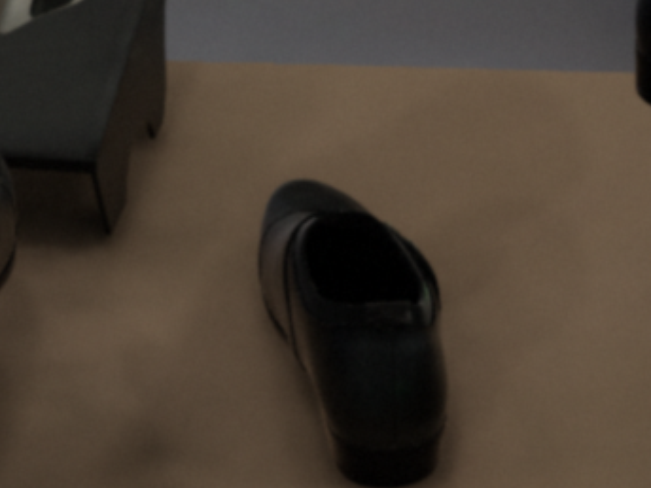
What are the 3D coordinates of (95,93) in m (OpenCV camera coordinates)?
(-0.139, -0.091, 1.652)

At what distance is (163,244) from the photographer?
1.656 m

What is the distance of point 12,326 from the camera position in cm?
158.5

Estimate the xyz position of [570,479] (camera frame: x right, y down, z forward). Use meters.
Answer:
(0.130, 0.125, 1.445)

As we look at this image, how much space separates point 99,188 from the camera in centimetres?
162.7

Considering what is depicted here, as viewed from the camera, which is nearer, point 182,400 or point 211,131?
point 182,400

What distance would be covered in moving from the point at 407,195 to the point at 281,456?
0.920 feet

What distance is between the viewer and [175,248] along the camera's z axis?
65.04 inches

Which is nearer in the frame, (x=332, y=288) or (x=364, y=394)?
(x=364, y=394)

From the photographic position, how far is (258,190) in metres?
1.708

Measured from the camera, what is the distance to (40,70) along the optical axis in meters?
1.669

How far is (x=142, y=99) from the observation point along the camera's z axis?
172.0cm

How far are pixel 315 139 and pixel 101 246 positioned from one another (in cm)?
18.0

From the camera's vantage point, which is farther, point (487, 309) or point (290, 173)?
point (290, 173)

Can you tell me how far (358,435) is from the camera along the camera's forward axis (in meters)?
1.421

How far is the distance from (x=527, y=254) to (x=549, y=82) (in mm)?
216

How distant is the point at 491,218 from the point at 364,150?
11.6 cm
